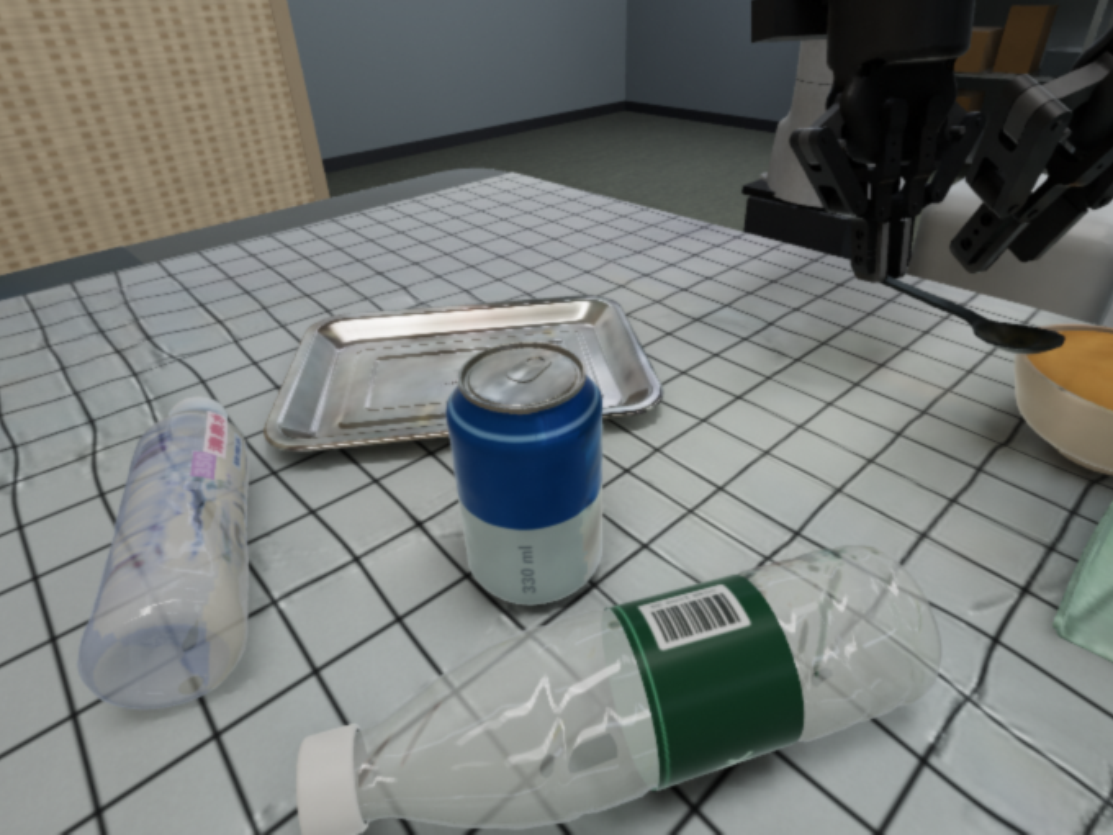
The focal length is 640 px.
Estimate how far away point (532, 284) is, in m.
0.625
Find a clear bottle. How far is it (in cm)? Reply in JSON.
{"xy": [184, 531], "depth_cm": 27.5}
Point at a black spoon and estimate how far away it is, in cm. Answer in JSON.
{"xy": [1046, 339], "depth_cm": 33.3}
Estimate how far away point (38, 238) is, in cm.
92.0
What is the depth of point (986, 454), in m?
0.394
